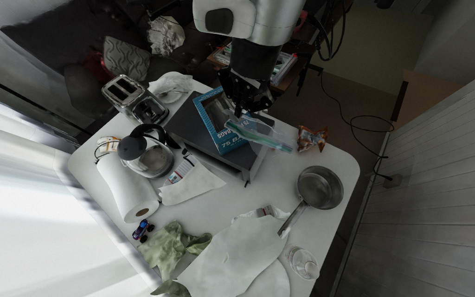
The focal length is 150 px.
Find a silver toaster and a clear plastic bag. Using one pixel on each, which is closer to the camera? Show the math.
Silver toaster: pixel (138, 100), depth: about 66.9 cm
Clear plastic bag: pixel (259, 136), depth: about 34.9 cm
Compare the depths: 34.9 < 66.9
Closer to the camera: clear plastic bag
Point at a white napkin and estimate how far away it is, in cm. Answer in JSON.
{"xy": [195, 183], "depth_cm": 64.9}
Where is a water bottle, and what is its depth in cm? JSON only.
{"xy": [311, 269], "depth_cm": 35.2}
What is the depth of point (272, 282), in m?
0.50
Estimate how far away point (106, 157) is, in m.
0.63
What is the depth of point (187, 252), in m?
0.56
